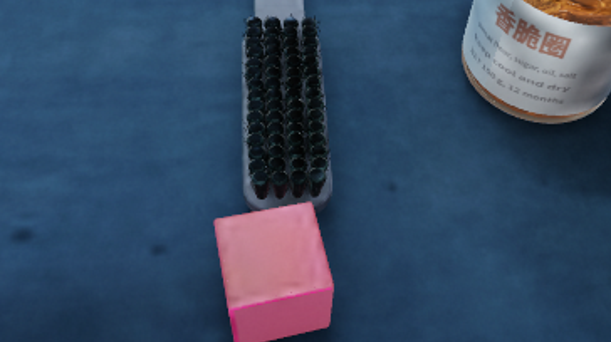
What's the grasp width for the pink cube?
Options: 4cm | 7cm
4cm
Figure out whether the pink cube or the clear snack tub located at (x=559, y=9) is nearer the camera.
Options: the clear snack tub | the pink cube
the pink cube
The clear snack tub located at (x=559, y=9) and the pink cube located at (x=266, y=307): distance?
Options: 32cm | 16cm
16cm
